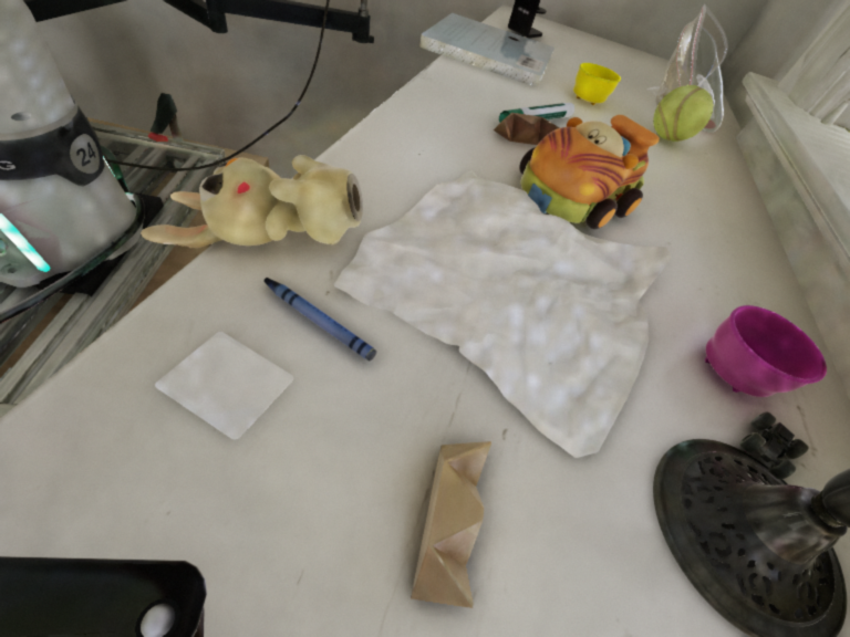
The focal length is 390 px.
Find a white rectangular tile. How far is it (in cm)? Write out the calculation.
Location: (200, 386)
Edges: (200, 416), (247, 347)
Apparent size = √((247 - 200)² + (416 - 347)²) = 83 px
Physical size ≈ 4.1 cm
Depth = focal length · physical size / apparent size = 390 · 4.1 / 83 = 19.3 cm
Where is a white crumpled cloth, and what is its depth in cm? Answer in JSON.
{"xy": [584, 332], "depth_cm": 25.4}
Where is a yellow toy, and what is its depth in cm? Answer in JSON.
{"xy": [240, 208], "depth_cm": 22.5}
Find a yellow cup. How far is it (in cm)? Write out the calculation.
Location: (598, 79)
Edges: (576, 76), (612, 91)
Apparent size = √((612 - 576)² + (91 - 76)²) = 39 px
Physical size ≈ 5.3 cm
Depth = focal length · physical size / apparent size = 390 · 5.3 / 39 = 53.0 cm
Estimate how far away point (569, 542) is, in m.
0.180
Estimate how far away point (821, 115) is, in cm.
44.9
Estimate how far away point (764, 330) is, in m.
0.269
